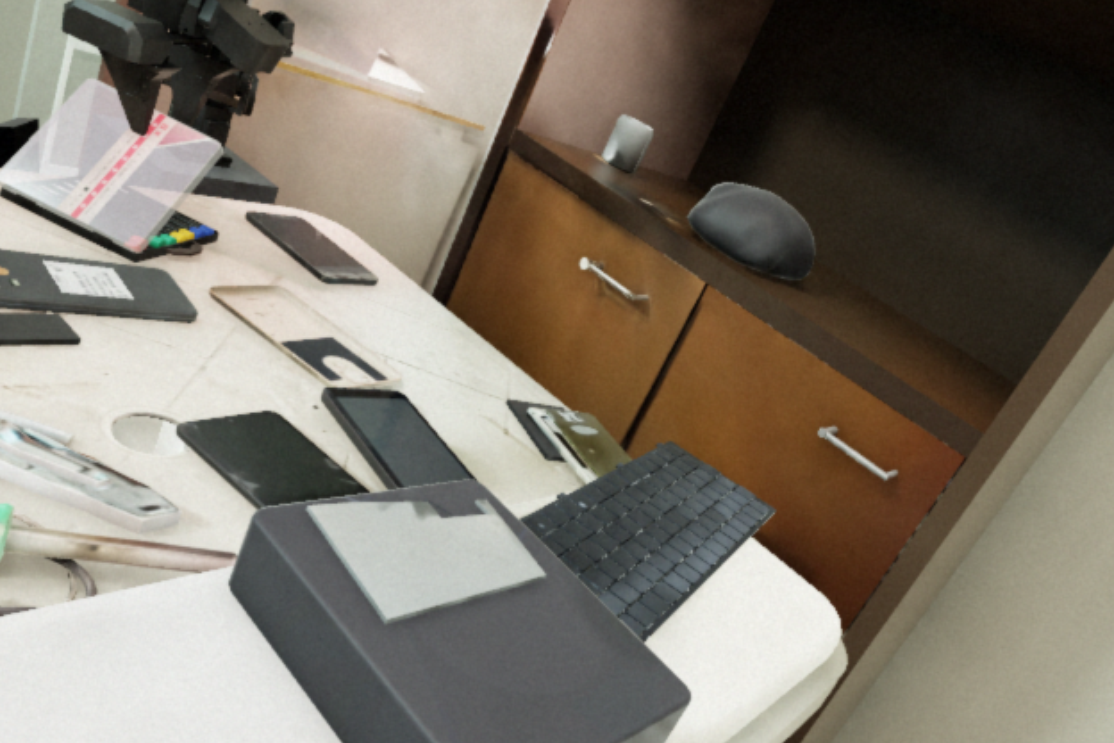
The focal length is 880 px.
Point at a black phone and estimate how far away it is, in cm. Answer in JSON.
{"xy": [397, 424], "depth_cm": 67.9}
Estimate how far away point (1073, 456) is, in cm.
109.2
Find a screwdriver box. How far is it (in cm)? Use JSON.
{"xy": [88, 156], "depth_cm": 72.8}
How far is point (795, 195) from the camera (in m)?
1.244
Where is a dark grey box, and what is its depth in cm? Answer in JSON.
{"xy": [375, 638], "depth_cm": 36.7}
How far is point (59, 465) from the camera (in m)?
0.471
